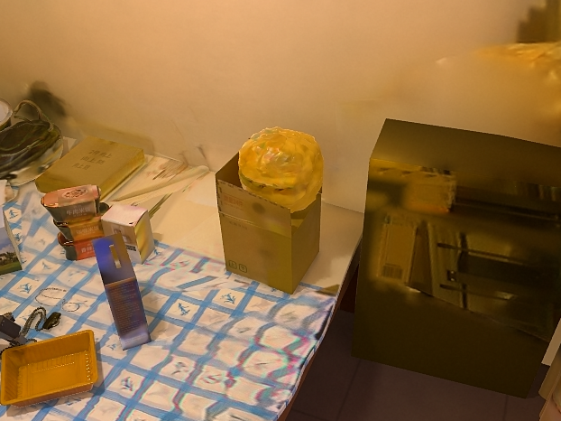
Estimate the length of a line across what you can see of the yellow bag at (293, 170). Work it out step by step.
Physical size ≈ 28.6 cm
Endpoints: (243, 145), (321, 184)
Apparent size = √((321 − 243)² + (184 − 145)²) = 87 px
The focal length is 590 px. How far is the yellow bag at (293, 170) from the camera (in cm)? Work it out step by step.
Depth = focal length × physical size / apparent size = 590 × 28.6 / 87 = 194.0 cm
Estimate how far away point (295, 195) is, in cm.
188.5
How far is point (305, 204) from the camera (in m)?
1.938
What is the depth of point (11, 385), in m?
1.771
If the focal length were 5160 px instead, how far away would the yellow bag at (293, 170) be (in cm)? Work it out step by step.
Depth = focal length × physical size / apparent size = 5160 × 28.6 / 87 = 1696.3 cm
